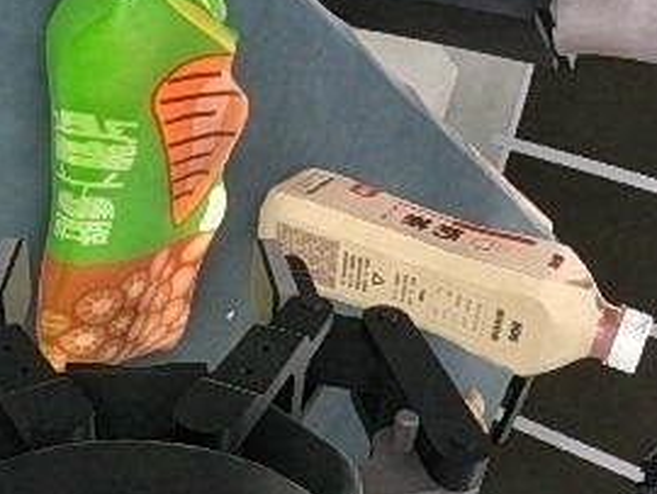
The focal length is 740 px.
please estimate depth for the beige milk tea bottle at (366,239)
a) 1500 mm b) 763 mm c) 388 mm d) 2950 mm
c

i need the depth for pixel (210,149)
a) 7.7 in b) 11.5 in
b

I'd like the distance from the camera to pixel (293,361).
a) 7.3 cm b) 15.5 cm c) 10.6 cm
b

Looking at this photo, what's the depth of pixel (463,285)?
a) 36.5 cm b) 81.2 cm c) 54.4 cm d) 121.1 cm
a

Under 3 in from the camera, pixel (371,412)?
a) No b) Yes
a

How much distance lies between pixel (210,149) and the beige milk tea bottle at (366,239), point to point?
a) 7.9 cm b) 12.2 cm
b

